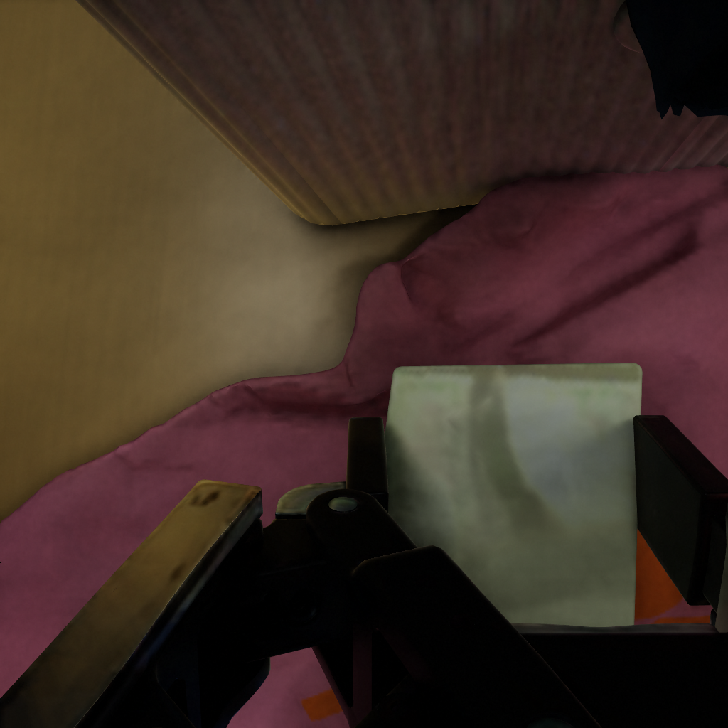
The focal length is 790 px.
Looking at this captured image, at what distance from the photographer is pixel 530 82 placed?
0.15m

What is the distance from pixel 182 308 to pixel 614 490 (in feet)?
0.49

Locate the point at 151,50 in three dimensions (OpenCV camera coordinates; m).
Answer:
(-0.034, -0.050, 0.126)

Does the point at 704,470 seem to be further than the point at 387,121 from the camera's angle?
No

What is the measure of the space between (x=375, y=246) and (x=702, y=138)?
0.319 feet

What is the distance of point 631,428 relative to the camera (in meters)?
0.17

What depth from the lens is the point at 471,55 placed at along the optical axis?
13.7cm

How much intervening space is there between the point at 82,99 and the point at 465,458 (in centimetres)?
18.7

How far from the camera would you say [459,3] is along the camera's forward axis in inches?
4.66

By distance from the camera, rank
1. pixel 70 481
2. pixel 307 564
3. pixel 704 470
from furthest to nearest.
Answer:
1. pixel 70 481
2. pixel 704 470
3. pixel 307 564

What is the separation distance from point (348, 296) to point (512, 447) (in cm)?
9.5

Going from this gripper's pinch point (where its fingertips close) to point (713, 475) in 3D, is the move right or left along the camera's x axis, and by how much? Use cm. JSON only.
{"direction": "right", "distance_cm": 3.1}

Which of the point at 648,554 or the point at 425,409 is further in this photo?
the point at 648,554

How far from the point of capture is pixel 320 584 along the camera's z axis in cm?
12.1

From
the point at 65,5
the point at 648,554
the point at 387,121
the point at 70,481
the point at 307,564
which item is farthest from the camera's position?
the point at 65,5

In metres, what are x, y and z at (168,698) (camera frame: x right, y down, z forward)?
(-0.021, 0.036, 0.085)

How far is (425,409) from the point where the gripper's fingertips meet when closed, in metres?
0.02

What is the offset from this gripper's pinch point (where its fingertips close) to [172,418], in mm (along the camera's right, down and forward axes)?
(-90, -3, 69)

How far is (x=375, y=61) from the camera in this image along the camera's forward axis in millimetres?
135

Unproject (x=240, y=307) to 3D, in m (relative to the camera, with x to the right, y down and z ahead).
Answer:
(-0.039, -0.018, 0.252)

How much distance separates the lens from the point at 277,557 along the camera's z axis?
12.0 cm

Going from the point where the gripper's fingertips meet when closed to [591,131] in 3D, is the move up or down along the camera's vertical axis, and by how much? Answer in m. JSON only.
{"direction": "up", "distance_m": 0.074}

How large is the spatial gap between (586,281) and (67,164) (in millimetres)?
173

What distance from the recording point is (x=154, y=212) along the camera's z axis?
259 millimetres

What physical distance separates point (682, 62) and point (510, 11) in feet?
0.10

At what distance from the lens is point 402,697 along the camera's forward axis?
3.42 inches

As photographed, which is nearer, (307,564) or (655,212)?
(307,564)
